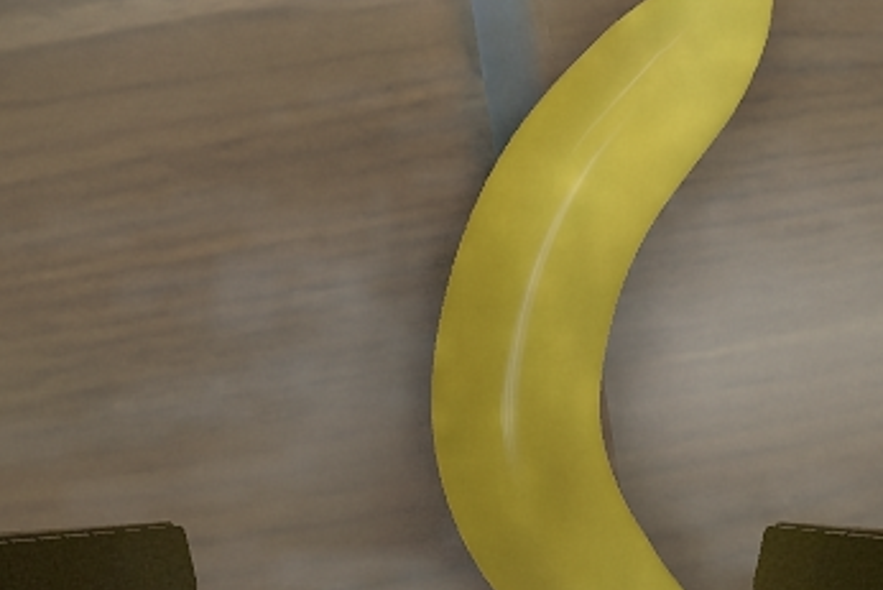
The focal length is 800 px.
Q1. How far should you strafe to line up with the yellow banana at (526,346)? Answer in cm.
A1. right: 0.9cm

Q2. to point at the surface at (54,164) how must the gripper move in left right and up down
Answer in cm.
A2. left: 11.0cm, up: 1.2cm

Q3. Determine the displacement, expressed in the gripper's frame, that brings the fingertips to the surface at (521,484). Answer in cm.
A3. right: 0.8cm, down: 3.1cm, forward: 4.9cm

